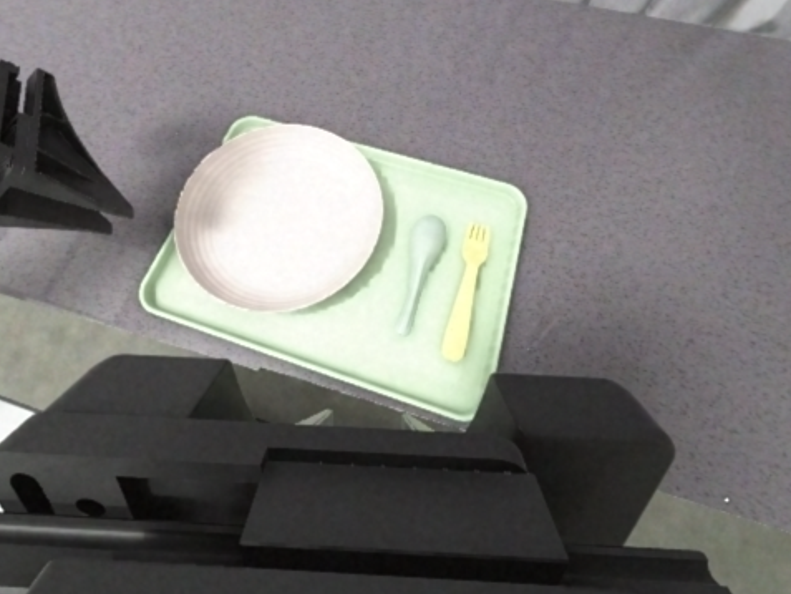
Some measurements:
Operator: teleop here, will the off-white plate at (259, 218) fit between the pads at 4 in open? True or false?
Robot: False
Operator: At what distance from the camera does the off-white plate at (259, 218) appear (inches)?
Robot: 15.1 in
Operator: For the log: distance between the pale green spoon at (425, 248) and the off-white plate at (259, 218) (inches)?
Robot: 7.5 in
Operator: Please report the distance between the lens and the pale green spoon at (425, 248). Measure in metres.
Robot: 0.351 m
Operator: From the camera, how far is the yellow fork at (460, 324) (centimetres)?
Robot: 33.5 cm
